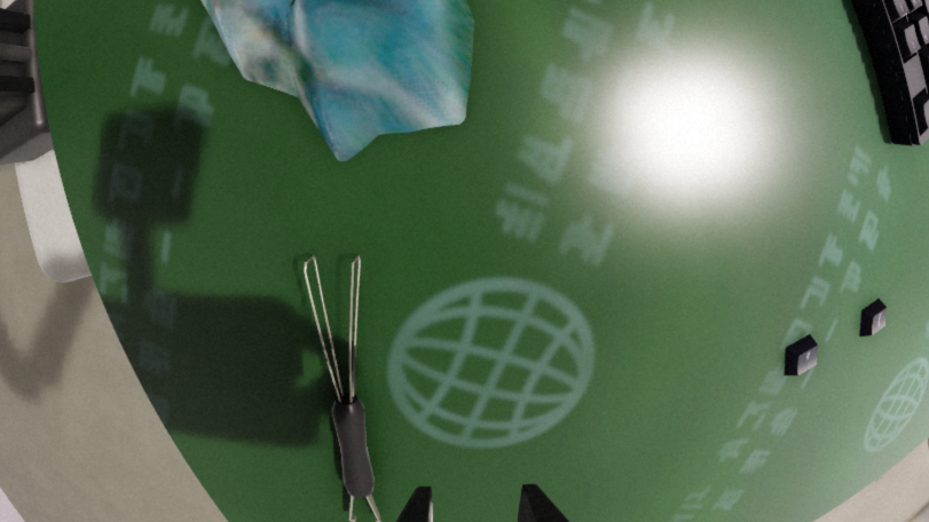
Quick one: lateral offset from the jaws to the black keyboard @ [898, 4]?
Right by 0.206 metres.

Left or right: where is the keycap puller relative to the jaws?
Left.

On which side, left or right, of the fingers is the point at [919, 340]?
Right.

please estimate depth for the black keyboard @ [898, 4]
0.114 metres.

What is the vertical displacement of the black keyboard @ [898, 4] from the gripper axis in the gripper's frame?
Up by 0.157 metres.

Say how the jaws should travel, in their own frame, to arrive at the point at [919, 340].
Right by 0.317 metres; down by 0.036 metres; forward by 0.087 metres.

